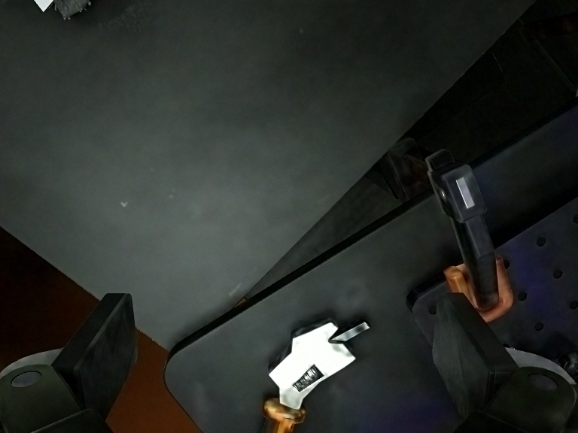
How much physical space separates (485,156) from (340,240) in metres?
0.806

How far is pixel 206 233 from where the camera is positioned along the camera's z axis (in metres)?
0.302

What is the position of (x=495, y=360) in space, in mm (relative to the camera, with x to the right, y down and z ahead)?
(44, 31, 105)

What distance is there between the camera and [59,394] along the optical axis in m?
0.091

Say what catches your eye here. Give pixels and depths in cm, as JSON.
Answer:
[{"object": "adjustable wrench", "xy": [328, 358], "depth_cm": 30.3}, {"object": "clamp", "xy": [479, 249], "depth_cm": 25.8}]

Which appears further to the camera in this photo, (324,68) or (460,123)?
(460,123)

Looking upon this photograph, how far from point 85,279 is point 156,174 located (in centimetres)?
8.0

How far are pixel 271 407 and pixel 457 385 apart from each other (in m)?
0.205

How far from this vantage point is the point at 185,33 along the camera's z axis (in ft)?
0.887

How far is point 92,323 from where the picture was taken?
0.120 m

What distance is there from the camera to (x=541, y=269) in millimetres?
300

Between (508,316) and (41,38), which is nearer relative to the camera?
(41,38)

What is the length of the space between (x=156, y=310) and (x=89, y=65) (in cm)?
15.1

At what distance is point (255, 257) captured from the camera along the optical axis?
12.17 inches

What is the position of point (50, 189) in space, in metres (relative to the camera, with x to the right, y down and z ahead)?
(-0.139, -0.016, 0.286)

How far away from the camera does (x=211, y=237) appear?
0.303 metres

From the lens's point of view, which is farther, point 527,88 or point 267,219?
point 527,88

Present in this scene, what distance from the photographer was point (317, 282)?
0.301m
